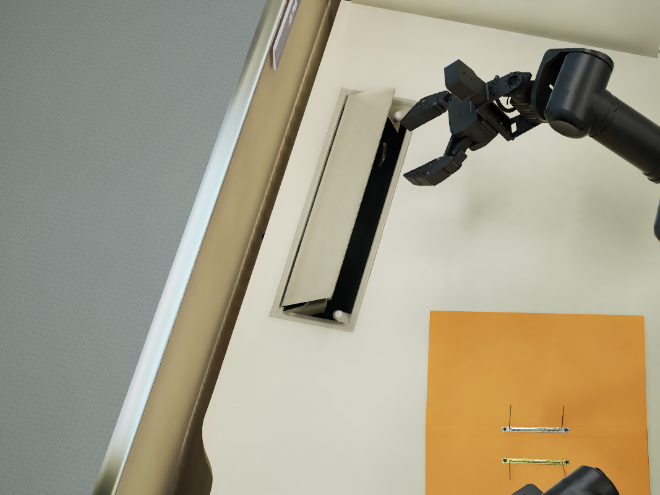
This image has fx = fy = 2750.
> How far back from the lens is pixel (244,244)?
448 centimetres
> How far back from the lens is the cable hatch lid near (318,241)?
447 centimetres
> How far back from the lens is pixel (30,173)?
557 centimetres
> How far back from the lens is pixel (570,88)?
422 centimetres
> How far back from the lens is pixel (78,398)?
522 centimetres
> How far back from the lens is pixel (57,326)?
533 centimetres
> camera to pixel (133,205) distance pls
552 centimetres
